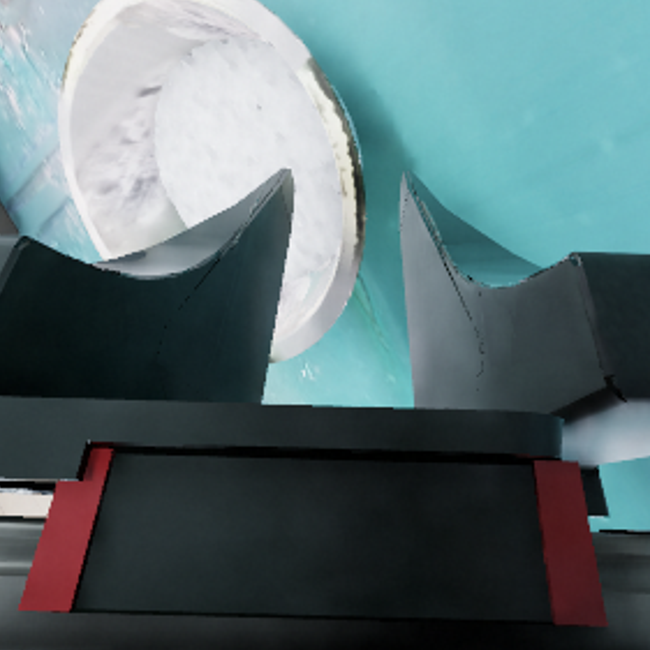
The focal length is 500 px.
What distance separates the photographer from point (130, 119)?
0.201m

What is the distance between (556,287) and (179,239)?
0.071m

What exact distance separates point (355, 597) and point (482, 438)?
11mm

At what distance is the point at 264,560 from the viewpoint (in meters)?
0.033

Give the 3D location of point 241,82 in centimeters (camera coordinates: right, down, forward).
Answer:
(-3.0, -9.4, 17.3)

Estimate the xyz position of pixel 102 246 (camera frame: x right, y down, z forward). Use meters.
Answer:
(-0.090, -0.039, 0.217)

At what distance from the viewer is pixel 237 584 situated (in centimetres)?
3.3

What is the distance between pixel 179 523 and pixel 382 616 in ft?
0.040

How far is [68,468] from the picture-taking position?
34 mm

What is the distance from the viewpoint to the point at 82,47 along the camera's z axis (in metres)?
0.167

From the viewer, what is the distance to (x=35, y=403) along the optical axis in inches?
1.37

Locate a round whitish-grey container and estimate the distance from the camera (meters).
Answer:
[107,146], 0.204 meters

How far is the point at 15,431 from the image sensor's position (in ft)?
0.113

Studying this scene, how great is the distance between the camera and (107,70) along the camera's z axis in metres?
0.178
